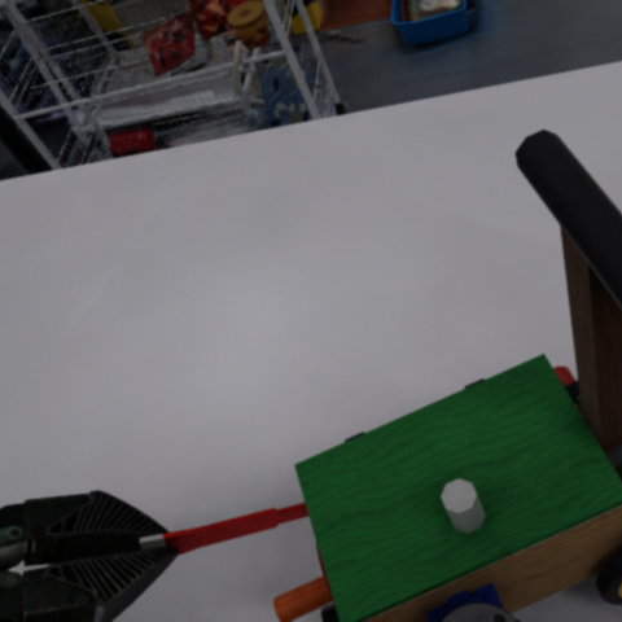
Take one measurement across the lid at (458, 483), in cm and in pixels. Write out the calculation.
True size ≈ 14.8 cm
Edge pixels: (318, 546), (588, 425)
Size in pixels = √((588 − 318)² + (546 − 425)²) = 296 px
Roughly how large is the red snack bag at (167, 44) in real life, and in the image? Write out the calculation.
True size ≈ 11.3 cm
Edge pixels: (147, 53), (194, 34)
Size in pixels = √((194 − 147)² + (53 − 34)²) = 51 px
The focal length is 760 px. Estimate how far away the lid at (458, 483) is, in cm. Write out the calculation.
Distance from the camera = focal length × true size ÷ size in pixels = 760 × 14.8 ÷ 296 = 38.0 cm
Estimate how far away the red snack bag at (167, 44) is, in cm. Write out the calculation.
Distance from the camera = focal length × true size ÷ size in pixels = 760 × 11.3 ÷ 51 = 168.4 cm
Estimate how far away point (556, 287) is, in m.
0.59
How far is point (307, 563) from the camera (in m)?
0.51
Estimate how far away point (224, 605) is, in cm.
50.7
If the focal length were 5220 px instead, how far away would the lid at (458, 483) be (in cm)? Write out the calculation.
Distance from the camera = focal length × true size ÷ size in pixels = 5220 × 14.8 ÷ 296 = 261.0 cm
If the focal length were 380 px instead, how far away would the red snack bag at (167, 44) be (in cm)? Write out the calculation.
Distance from the camera = focal length × true size ÷ size in pixels = 380 × 11.3 ÷ 51 = 84.2 cm
